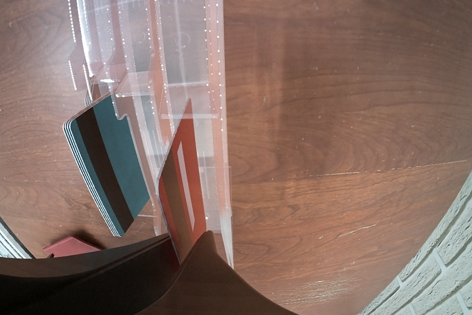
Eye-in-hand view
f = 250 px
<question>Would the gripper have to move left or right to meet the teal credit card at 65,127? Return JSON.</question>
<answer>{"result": "left"}</answer>
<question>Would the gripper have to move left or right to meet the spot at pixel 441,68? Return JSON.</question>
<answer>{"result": "right"}</answer>
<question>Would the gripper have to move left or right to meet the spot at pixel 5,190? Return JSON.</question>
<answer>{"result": "left"}</answer>
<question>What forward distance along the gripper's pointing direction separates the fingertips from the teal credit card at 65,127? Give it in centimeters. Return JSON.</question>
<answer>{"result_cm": 2.4}</answer>
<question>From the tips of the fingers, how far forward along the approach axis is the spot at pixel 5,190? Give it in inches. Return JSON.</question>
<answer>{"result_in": 3.8}</answer>
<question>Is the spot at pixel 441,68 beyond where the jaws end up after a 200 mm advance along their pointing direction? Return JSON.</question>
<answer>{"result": false}</answer>
